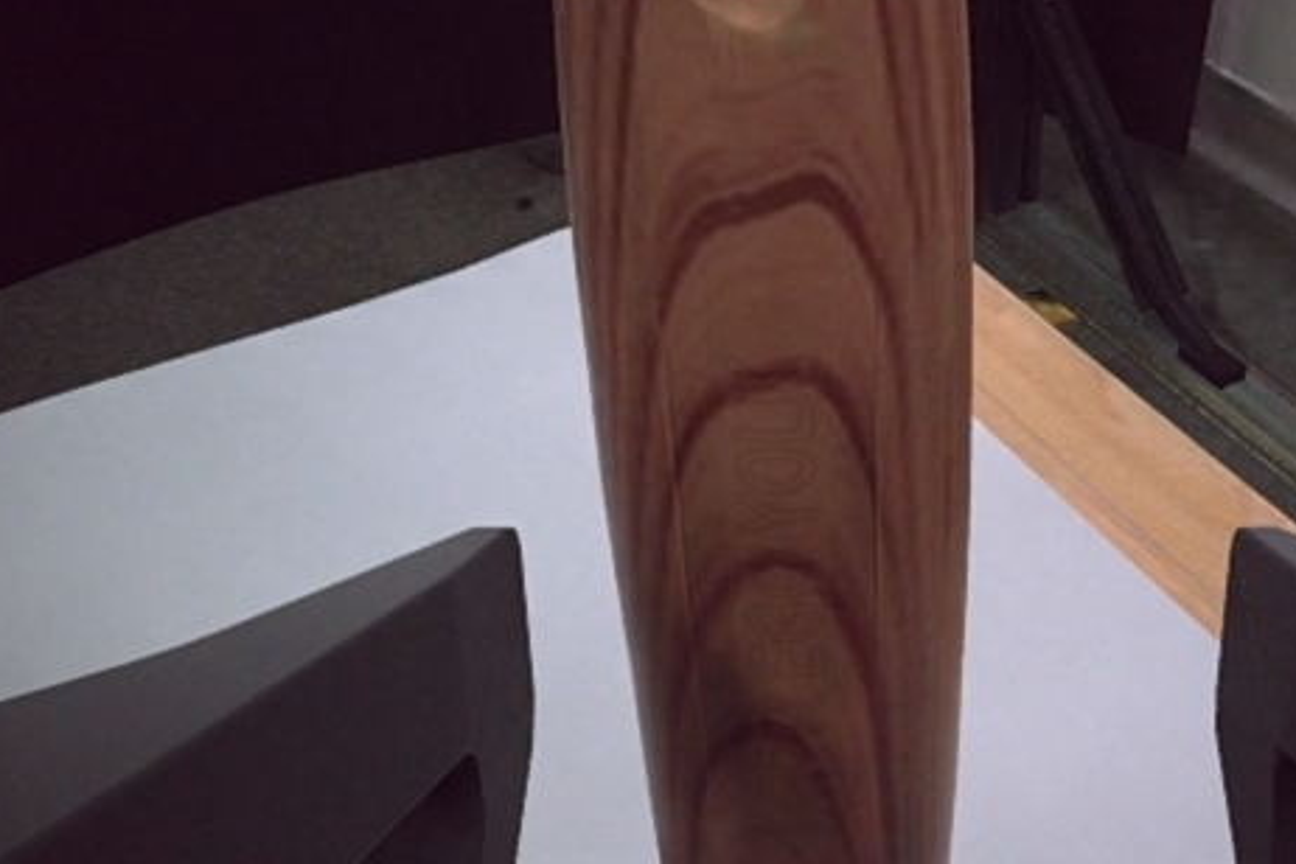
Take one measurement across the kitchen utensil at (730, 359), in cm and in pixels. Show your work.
Real span ≈ 2.3 cm
Edges: (586, 365), (972, 350)
Apparent span = √((972 - 586)² + (365 - 350)²) = 386 px
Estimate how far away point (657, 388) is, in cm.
10.4
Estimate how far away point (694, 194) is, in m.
0.095
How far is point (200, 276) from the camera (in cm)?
181.7
